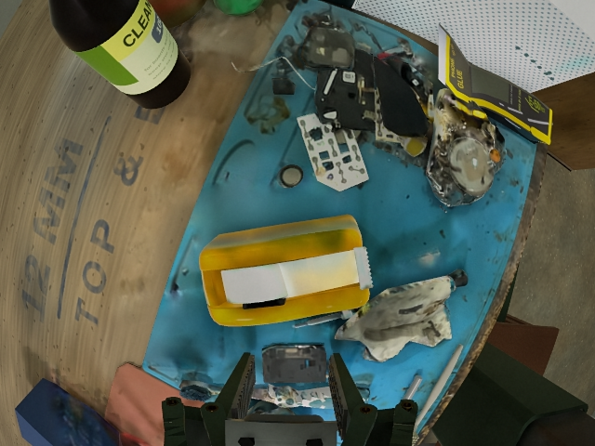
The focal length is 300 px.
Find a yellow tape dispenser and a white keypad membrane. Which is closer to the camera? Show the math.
Yellow tape dispenser: pixel (332, 251), depth ≈ 16.9 cm
White keypad membrane: pixel (342, 168), depth ≈ 20.8 cm
Compare the depths: 16.9 < 20.8
Answer: yellow tape dispenser
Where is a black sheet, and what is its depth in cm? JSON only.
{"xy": [412, 119], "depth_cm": 20.2}
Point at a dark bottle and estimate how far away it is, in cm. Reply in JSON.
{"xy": [150, 61], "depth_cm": 15.7}
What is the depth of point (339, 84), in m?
0.204
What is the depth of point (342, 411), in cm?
12.7
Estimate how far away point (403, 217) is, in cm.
21.0
